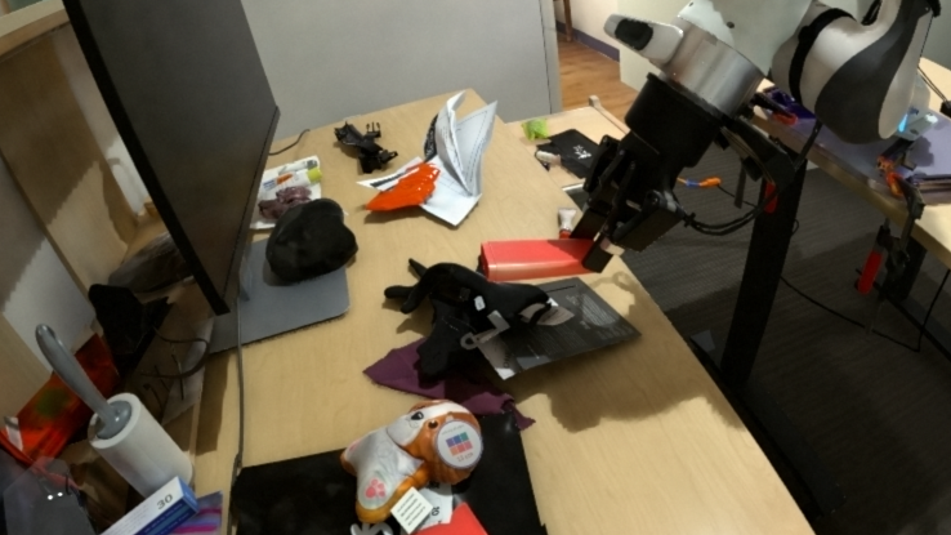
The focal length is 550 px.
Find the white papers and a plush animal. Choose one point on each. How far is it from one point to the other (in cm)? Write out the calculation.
White papers: pixel (470, 143), depth ≈ 88.7 cm
Plush animal: pixel (402, 445), depth ≈ 43.7 cm
Offset across the image ≈ 40.3 cm
Depth offset = 88.7 - 43.7 = 45.0 cm
Straight-line distance = sqrt(offset across the image^2 + depth offset^2) = sqrt(40.3^2 + 45.0^2) = 60.4 cm
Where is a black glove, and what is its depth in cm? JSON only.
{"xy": [460, 320], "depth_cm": 58.0}
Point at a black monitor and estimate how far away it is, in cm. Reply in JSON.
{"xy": [161, 57], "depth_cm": 40.4}
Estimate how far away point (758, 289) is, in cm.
108.4
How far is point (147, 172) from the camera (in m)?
0.364
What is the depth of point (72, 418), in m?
0.489
